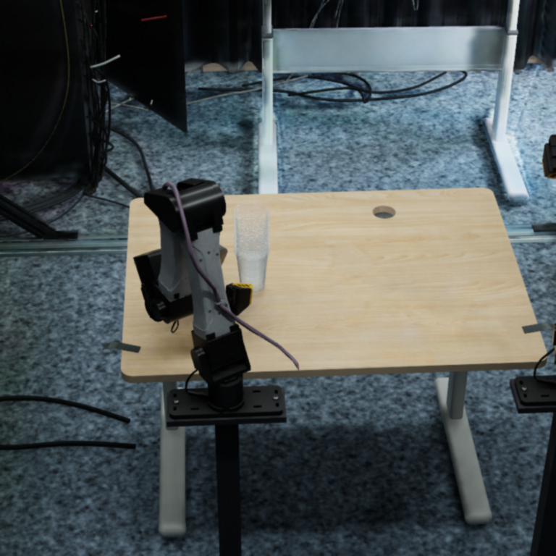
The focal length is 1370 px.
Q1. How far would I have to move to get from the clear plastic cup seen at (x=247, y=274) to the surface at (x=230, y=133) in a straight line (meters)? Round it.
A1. 1.8 meters

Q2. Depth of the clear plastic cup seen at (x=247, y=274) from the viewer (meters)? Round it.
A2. 2.7 meters

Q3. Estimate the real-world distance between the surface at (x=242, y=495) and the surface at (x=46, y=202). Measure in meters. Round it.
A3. 1.3 meters

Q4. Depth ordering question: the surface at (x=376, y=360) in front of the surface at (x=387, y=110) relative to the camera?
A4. yes

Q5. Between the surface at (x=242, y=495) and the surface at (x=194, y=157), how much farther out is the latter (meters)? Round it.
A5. 1.2 meters

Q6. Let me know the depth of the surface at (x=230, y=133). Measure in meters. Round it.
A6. 4.4 meters

